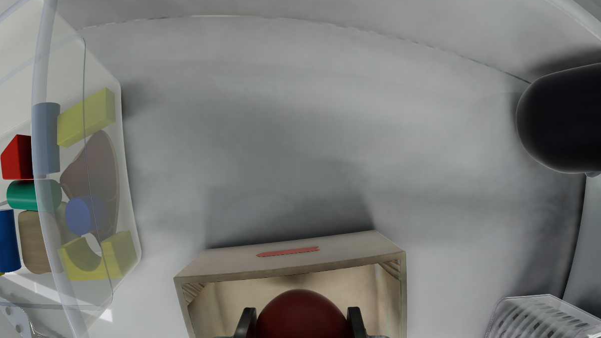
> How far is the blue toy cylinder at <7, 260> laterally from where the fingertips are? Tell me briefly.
29.6cm to the left, approximately.
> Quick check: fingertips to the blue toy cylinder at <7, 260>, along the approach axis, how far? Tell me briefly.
Looks like 0.7cm.
